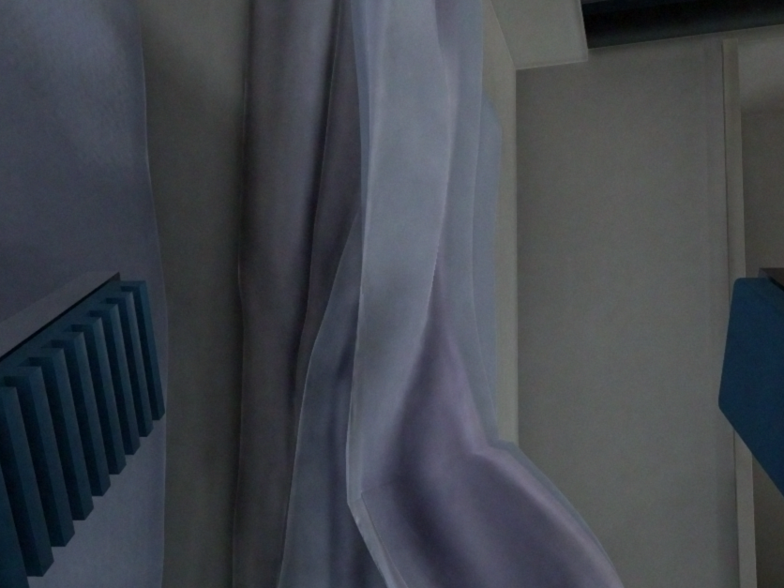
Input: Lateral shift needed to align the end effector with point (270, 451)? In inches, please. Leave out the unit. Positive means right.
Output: -2.6
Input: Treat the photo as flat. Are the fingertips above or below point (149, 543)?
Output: above
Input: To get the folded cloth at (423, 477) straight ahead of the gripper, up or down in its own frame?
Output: down
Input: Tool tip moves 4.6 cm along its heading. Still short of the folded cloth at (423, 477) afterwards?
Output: no
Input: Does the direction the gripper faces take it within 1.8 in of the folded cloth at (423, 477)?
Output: yes
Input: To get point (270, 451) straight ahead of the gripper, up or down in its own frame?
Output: down
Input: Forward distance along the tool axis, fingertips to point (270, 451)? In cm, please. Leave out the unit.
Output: 18.6
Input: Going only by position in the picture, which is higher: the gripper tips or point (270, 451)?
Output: the gripper tips
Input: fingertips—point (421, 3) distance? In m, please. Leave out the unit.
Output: 0.055
